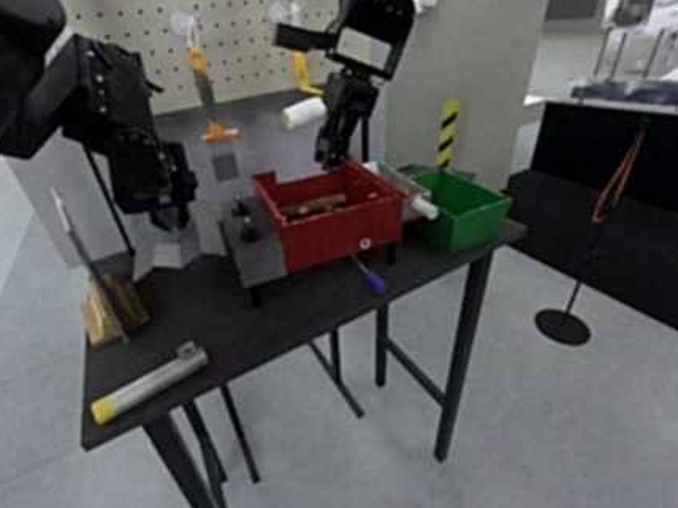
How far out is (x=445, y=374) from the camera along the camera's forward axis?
4.712 ft

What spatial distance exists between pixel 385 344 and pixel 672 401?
1.01 m

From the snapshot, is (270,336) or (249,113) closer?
(270,336)

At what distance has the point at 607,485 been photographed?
1.14 meters

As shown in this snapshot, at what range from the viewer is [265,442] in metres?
1.23

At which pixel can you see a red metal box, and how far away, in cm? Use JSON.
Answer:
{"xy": [319, 235], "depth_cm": 50.3}

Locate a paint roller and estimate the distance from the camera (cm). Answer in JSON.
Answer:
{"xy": [298, 111], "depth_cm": 61.1}

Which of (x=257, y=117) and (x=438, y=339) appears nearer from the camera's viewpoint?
(x=257, y=117)

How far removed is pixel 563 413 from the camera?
4.306ft

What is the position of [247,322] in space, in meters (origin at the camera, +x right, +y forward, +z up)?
(-0.142, 0.511, -0.097)

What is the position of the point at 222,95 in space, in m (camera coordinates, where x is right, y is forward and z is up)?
(-0.224, 0.599, 0.303)

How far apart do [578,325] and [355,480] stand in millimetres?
1151

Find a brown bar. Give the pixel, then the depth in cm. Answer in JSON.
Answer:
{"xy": [323, 204], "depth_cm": 60.6}

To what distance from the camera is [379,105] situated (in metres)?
0.85

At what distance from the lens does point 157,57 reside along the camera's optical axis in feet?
1.69

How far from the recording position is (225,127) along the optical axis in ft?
2.19

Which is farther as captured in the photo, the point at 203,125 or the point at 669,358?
the point at 669,358

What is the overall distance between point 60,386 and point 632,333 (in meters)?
2.41

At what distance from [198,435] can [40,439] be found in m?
0.79

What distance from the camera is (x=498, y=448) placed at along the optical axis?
1220 millimetres
